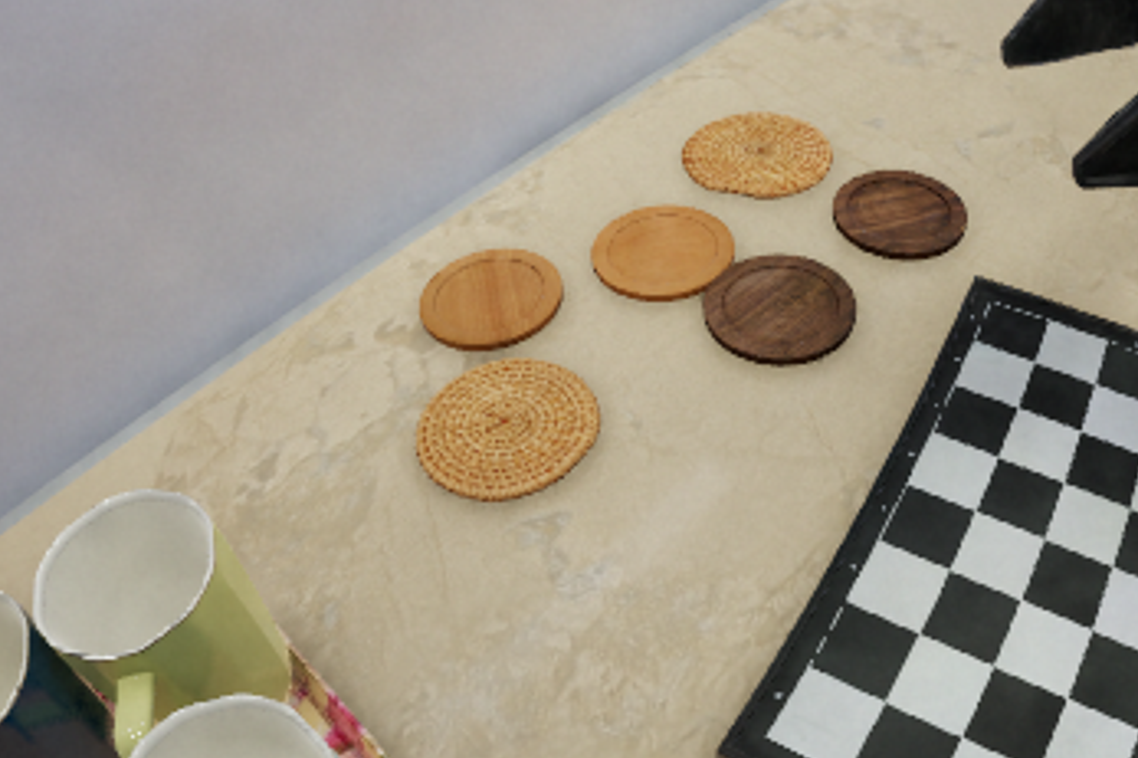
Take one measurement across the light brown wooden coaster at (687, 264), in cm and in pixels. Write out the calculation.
True span ≈ 9.1 cm
Edges: (590, 252), (733, 252)
Span in pixels = 733 - 590 = 143 px
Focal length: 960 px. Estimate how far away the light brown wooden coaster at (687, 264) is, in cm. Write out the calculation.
Depth = focal length * true span / span in pixels = 960 * 9.1 / 143 = 61.1 cm
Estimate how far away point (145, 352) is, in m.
0.613
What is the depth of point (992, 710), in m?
0.326
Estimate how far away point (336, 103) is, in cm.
61.9
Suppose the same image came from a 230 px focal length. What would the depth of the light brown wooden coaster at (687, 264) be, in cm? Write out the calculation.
Depth = focal length * true span / span in pixels = 230 * 9.1 / 143 = 14.6 cm
